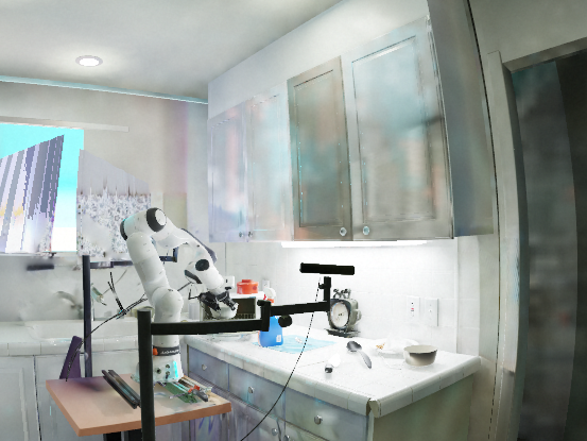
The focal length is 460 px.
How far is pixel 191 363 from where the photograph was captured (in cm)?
228.1

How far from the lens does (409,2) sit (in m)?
1.569

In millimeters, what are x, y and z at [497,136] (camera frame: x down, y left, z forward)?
(-300, -785, 1632)

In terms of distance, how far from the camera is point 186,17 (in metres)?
1.911

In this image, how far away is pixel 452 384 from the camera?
5.232ft

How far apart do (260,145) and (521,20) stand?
54.90 inches

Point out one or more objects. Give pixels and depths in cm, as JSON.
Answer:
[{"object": "counter drawer", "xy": [317, 418], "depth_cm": 147.4}, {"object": "dark scale clock", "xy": [347, 308], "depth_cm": 221.3}, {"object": "cabinet door", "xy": [410, 179], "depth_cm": 159.9}]

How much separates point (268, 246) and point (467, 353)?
1445mm

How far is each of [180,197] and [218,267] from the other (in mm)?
559

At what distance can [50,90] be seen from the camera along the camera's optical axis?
98.40 inches

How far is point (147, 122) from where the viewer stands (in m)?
2.905

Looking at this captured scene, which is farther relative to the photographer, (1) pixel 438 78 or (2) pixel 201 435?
(2) pixel 201 435

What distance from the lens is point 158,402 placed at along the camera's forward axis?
1.649 m

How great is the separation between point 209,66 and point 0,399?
2121 millimetres

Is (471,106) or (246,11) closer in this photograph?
(471,106)

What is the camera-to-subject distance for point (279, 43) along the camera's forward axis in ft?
7.294

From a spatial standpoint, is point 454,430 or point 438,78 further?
point 454,430

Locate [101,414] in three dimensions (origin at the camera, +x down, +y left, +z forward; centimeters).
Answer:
(71.6, 66.1, 146.1)
